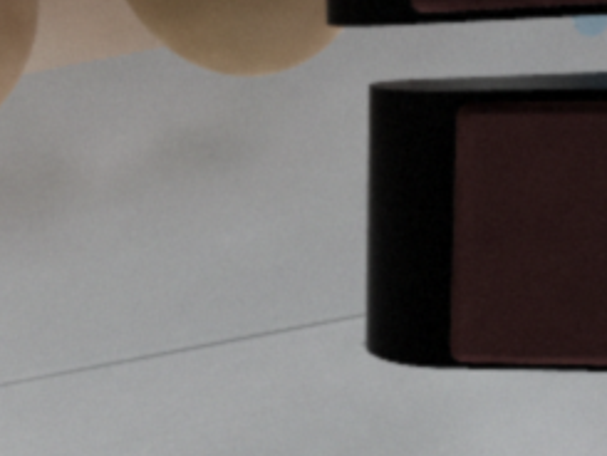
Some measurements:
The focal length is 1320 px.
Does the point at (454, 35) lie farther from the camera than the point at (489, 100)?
Yes
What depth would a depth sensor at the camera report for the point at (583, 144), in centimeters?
12 centimeters
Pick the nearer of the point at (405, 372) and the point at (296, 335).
The point at (296, 335)
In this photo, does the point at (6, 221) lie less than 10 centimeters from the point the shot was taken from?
No
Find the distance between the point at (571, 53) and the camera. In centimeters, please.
35 centimeters
